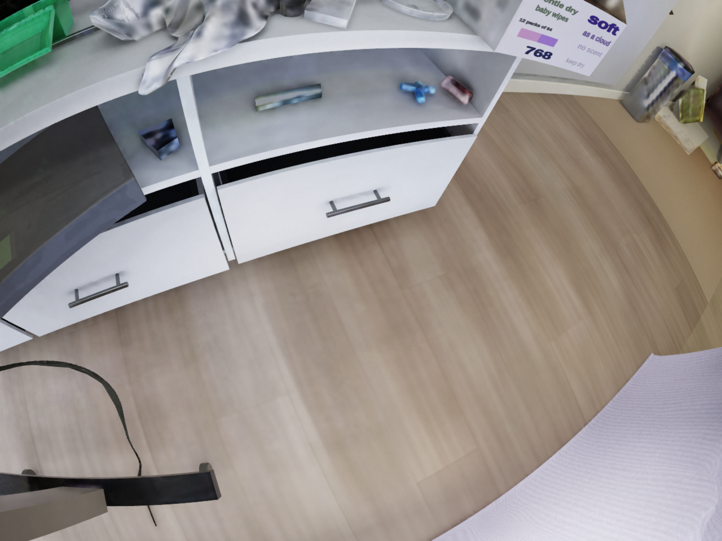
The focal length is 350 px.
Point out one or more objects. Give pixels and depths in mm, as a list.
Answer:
- small dark block (168,143): 435 mm
- slim rectangular box (315,92): 547 mm

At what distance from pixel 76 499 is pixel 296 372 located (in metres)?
0.549

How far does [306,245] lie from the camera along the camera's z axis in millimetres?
883

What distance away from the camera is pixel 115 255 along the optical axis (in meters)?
0.482

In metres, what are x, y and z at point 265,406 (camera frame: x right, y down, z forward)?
(-0.208, 0.298, 0.700)

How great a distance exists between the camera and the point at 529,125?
4.391ft

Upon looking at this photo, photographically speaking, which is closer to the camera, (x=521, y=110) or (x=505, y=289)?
(x=505, y=289)

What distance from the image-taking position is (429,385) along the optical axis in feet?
2.578

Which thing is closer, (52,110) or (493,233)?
(52,110)

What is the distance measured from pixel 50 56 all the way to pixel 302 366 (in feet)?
2.486

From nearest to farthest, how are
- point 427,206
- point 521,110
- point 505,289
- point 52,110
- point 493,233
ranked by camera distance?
point 52,110 < point 427,206 < point 505,289 < point 493,233 < point 521,110

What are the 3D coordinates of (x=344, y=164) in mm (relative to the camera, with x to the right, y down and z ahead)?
(-28, -180, 571)

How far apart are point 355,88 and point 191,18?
35.5cm

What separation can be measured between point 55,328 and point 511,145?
158.4 centimetres

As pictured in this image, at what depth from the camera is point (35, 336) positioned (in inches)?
24.58

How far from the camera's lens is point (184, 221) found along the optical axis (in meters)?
0.502

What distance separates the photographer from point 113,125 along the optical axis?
0.461 meters

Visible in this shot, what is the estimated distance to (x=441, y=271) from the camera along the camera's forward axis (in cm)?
92.4
